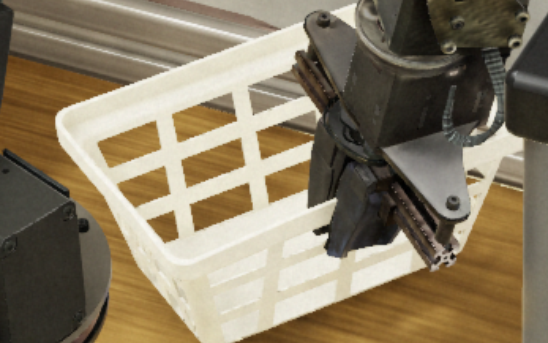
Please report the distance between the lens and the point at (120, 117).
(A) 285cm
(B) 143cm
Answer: B
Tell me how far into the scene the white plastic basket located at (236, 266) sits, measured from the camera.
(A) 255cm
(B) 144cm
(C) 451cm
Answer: B
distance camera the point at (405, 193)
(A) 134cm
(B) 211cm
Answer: A
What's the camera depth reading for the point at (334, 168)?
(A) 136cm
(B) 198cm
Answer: A
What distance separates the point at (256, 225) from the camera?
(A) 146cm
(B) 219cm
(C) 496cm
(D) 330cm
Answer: A
